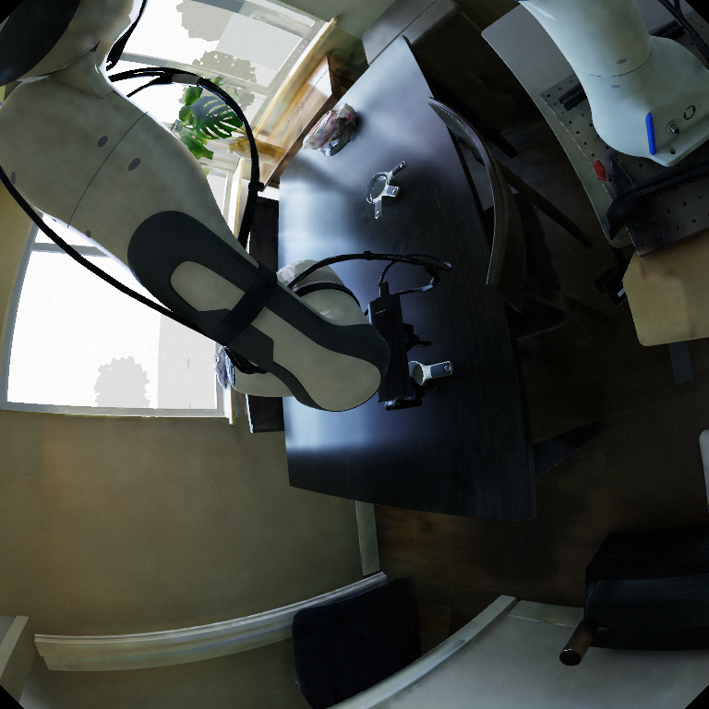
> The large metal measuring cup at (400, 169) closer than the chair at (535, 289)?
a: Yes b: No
b
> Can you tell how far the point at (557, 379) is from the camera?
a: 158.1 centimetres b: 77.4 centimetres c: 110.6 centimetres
c
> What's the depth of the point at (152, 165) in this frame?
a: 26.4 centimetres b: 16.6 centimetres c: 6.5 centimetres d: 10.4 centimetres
b
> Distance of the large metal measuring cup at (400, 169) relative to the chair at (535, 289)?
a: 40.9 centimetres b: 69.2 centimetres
a
